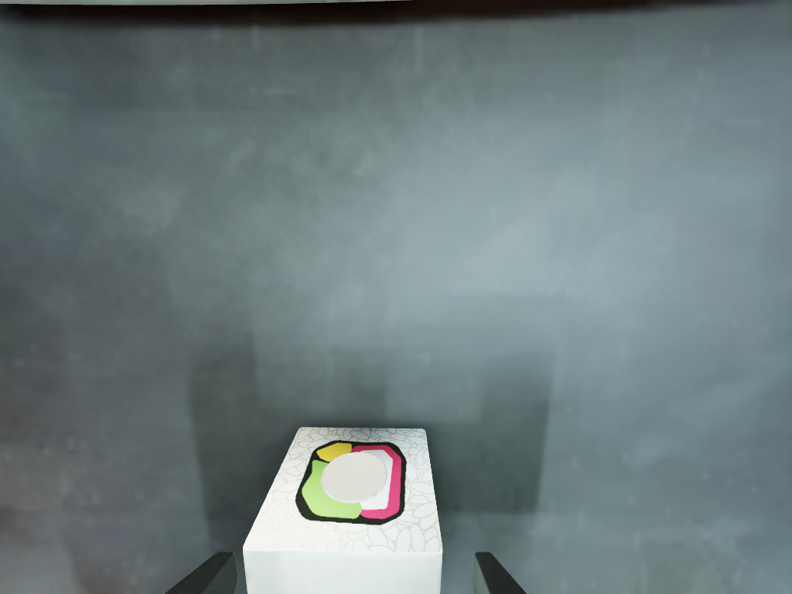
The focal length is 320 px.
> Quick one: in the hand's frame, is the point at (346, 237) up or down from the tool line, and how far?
Move 8 centimetres up.
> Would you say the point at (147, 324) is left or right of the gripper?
Pretty sure it's left.
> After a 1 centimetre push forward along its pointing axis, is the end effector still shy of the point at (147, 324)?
Yes.
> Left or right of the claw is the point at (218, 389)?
Going by the photo, left.
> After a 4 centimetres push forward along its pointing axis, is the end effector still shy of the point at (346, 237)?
No.
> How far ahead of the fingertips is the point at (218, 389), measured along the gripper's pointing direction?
About 2 centimetres.
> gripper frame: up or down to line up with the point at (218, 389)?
Shift up.
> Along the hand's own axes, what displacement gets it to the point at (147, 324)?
The gripper should go 6 centimetres left, 6 centimetres up and 2 centimetres forward.
